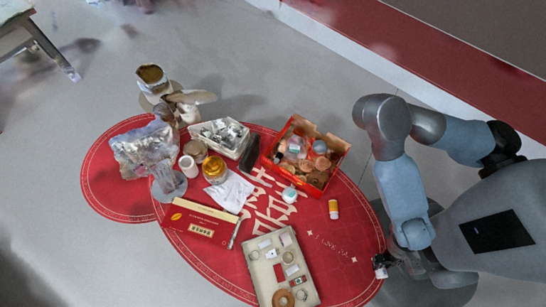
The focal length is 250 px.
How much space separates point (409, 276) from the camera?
3.609 ft

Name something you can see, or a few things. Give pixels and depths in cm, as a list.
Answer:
- shallow open box (262, 287): 92.2 cm
- black flat packet (247, 160): 108.0 cm
- grey stand (175, 183): 97.8 cm
- flat red box (217, 229): 98.8 cm

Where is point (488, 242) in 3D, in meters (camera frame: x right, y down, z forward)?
(0.522, 0.216, 0.605)

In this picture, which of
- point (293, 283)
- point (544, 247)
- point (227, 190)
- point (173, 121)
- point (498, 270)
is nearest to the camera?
point (544, 247)

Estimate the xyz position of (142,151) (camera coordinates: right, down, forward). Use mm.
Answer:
(-557, -11, 1067)

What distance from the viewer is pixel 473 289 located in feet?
3.684

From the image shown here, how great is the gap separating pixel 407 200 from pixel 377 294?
0.721 m

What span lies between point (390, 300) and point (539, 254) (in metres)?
0.709

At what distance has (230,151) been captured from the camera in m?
1.068

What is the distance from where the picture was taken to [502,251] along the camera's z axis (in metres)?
0.584

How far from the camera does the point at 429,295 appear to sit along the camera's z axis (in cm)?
108.7

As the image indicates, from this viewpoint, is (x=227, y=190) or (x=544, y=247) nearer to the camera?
(x=544, y=247)

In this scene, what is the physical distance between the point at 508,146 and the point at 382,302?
33.31 inches

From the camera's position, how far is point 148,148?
106.8 centimetres

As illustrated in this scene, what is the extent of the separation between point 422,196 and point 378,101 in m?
0.275

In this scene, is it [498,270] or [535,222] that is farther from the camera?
[498,270]

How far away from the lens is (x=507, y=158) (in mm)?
612

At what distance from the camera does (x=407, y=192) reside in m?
0.616
